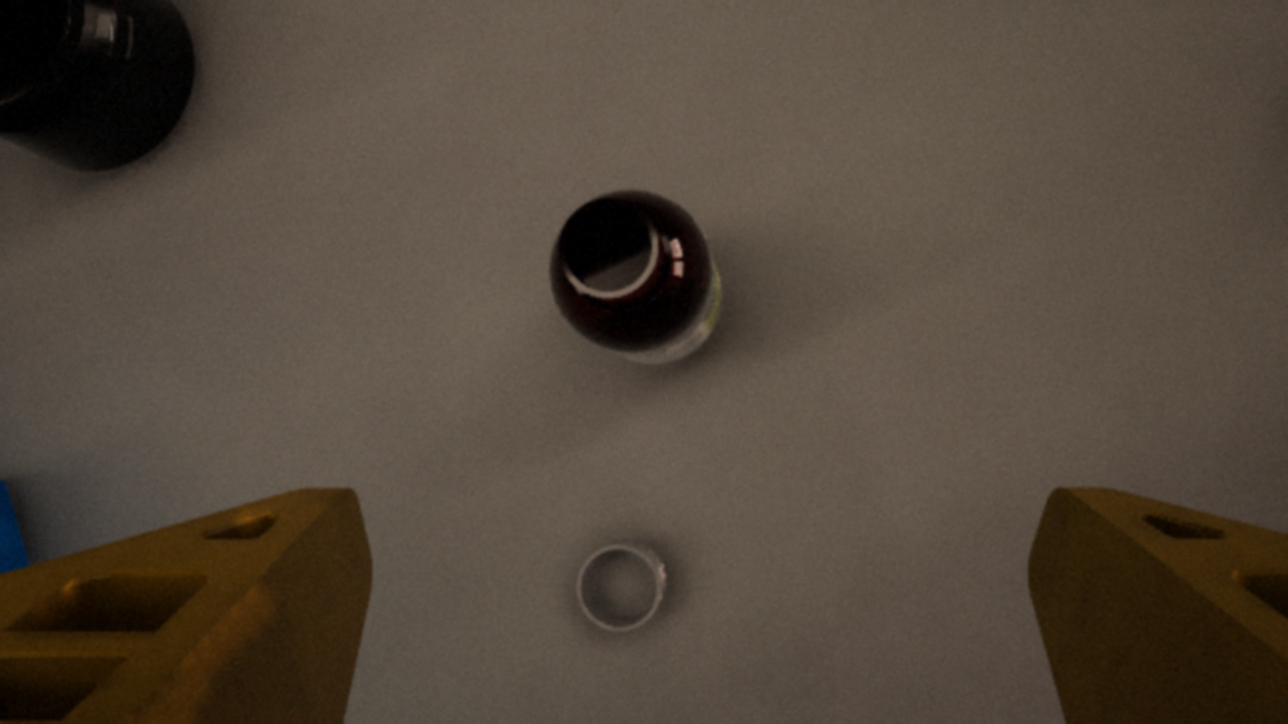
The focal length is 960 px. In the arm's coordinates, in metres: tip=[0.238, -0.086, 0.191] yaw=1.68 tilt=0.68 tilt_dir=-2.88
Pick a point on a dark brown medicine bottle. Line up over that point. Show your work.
Dark brown medicine bottle: pixel (653, 308)
Going straight down, the gripper lands at: (746, 447)
Gap right in the image ≈ -0.023 m
Gap up in the image ≈ 0.041 m
Image right, in the arm's axes = (cos(yaw), sin(yaw)) = (cos(1.68), sin(1.68)) = (-0.109, 0.994)
Image up, in the arm's axes = (-sin(yaw), cos(yaw)) = (-0.994, -0.109)
Move = gap right × image right + gap up × image up = -0.023 × (-0.109, 0.994) + 0.041 × (-0.994, -0.109) = (-0.038, -0.027) m
Goal = tip + move = (0.238, -0.086) + (-0.038, -0.027) = (0.200, -0.113) m
Length of the move = √((-0.038)² + (-0.027)²) = 0.047 m
Already lined up (within 0.02 m)? 0.047 ≥ 0.02, so no
